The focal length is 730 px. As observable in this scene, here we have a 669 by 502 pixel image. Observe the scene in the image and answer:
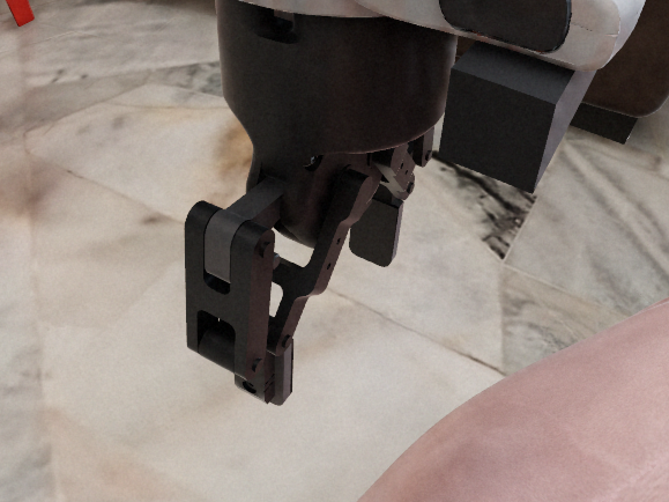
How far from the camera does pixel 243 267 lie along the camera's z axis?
206mm

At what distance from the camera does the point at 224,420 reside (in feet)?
2.156

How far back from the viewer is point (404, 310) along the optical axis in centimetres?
76.7

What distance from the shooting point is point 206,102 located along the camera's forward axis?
1.046 m

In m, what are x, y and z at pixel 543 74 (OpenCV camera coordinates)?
(0.049, -0.041, 0.162)

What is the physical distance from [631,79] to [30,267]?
0.798 m

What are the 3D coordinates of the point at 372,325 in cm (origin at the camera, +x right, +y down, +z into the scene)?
(4.0, 7.6, 75.0)

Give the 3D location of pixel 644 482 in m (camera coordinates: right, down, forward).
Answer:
(0.144, 0.101, 0.301)

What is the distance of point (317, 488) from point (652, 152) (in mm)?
721

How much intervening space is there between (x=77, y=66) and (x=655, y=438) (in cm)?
106.9

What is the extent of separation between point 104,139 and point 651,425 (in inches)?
33.06

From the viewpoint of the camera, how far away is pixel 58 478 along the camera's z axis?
0.599 meters

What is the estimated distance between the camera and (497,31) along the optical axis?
0.530ft

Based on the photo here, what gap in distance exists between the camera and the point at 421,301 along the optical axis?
0.777 meters

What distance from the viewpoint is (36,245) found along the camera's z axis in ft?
2.678

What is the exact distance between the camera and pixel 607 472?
11.92 inches
